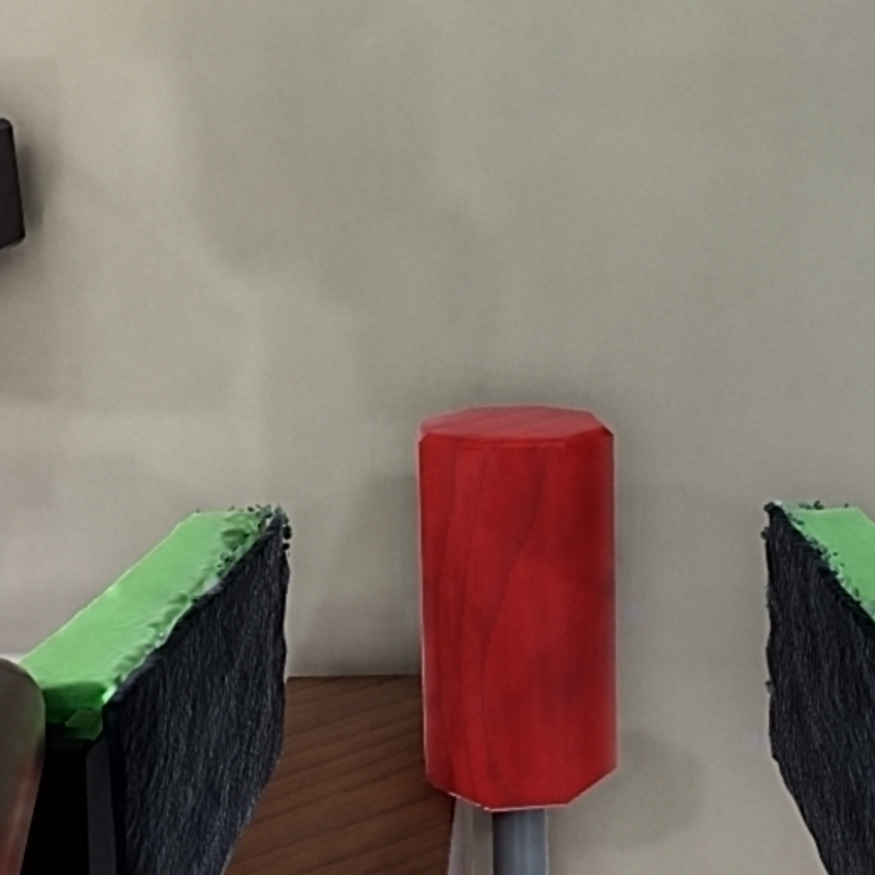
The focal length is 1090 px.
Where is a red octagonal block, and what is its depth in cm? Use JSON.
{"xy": [559, 729], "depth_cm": 10.8}
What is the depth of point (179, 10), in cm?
13.8
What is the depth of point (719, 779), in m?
0.14
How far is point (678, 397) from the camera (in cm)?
14.1
